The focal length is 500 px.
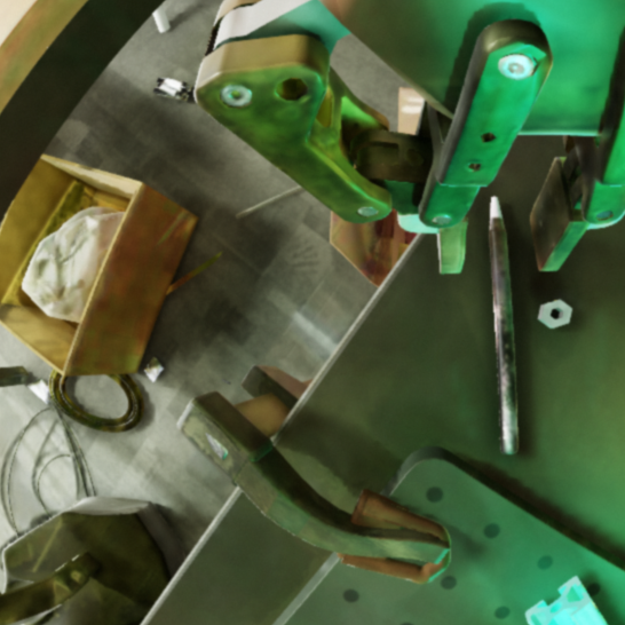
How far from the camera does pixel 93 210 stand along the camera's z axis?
36.57 inches

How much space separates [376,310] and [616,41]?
131 mm

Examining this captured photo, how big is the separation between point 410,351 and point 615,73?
0.125 metres

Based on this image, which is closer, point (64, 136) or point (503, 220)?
point (503, 220)

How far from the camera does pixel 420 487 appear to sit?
0.536ft

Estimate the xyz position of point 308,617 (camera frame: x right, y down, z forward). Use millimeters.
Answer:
(-6, 116, 168)

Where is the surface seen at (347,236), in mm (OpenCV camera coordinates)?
(52, -114, 743)

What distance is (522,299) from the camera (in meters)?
0.172

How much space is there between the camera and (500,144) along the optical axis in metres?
0.083

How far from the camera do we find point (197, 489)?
3.266ft

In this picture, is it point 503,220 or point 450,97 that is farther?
point 503,220

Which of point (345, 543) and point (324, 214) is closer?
point (345, 543)

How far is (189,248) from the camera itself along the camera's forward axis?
102.9 cm

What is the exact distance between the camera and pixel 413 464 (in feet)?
0.543

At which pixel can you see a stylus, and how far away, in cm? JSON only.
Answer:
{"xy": [499, 271], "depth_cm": 16.8}

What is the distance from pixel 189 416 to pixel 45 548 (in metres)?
0.875

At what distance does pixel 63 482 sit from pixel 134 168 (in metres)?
0.749

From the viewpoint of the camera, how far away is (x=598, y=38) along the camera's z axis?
0.205 feet
